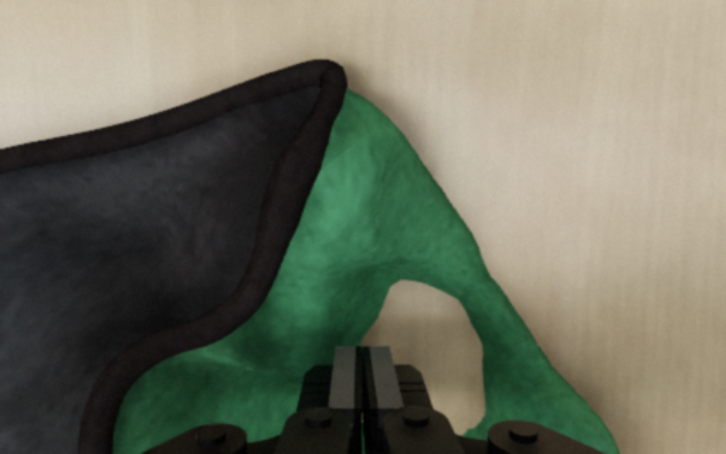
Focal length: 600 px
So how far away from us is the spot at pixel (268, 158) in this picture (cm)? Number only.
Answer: 14.7
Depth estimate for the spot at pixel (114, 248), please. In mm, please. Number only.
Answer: 156
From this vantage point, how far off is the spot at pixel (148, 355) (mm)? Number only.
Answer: 140
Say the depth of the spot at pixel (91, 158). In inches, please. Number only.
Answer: 6.1
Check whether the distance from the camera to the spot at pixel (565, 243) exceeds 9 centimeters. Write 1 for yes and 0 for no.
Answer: 1
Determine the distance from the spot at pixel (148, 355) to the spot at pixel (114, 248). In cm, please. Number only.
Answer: 3.3
